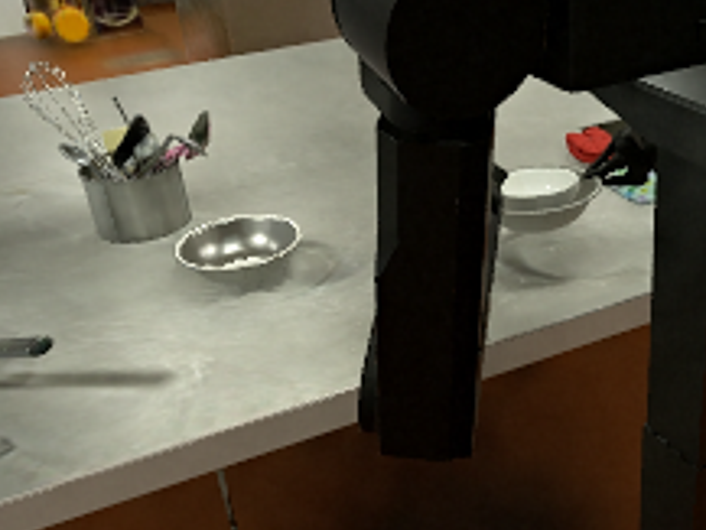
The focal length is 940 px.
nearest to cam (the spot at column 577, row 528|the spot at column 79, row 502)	the spot at column 79, row 502
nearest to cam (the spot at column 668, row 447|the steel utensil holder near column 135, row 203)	the spot at column 668, row 447
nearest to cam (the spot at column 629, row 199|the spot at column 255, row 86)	the spot at column 629, row 199
